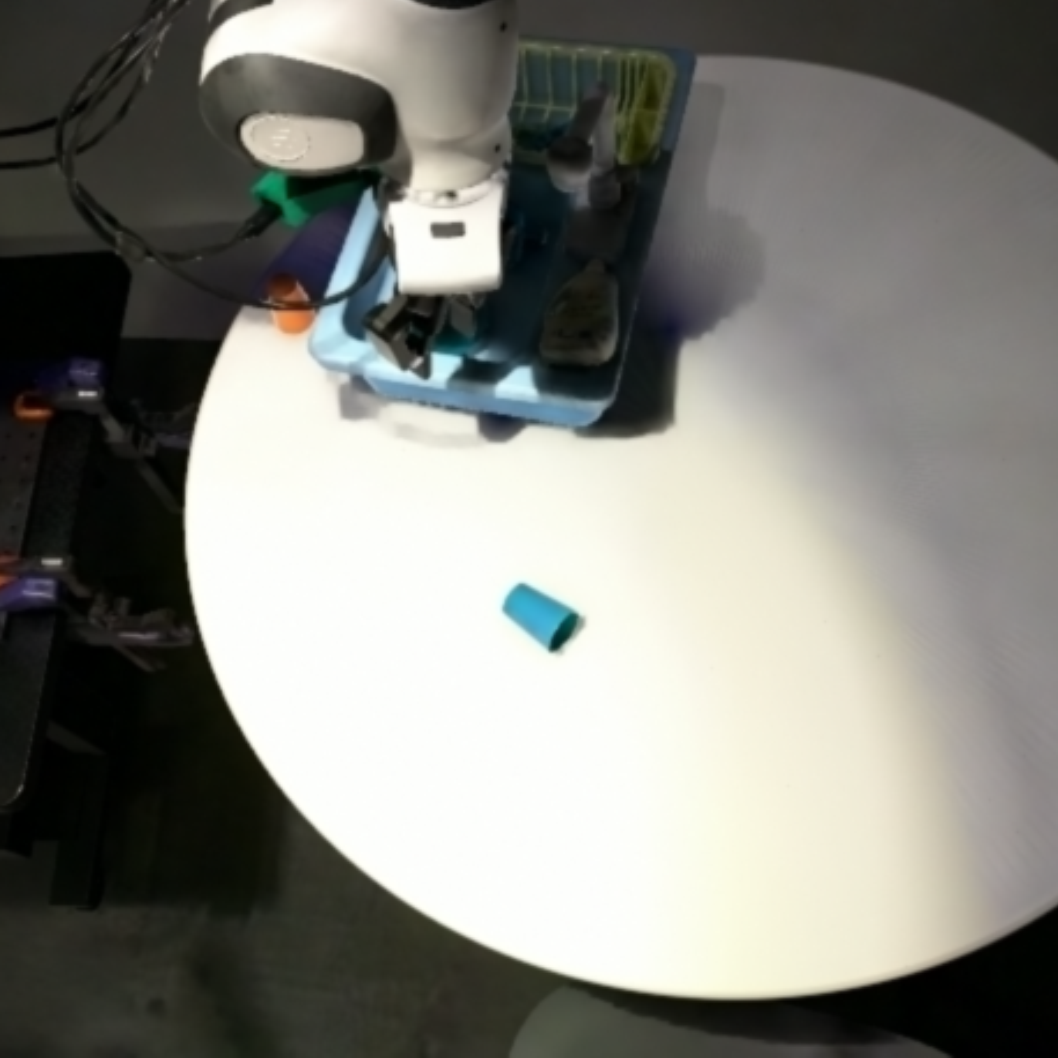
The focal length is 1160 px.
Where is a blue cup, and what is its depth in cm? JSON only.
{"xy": [540, 623], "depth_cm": 92.4}
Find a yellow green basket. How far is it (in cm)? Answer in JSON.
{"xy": [642, 140], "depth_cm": 108.2}
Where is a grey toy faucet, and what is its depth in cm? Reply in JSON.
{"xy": [568, 172], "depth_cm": 79.9}
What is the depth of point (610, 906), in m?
0.859
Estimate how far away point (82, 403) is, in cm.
113.8
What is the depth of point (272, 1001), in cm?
185.4
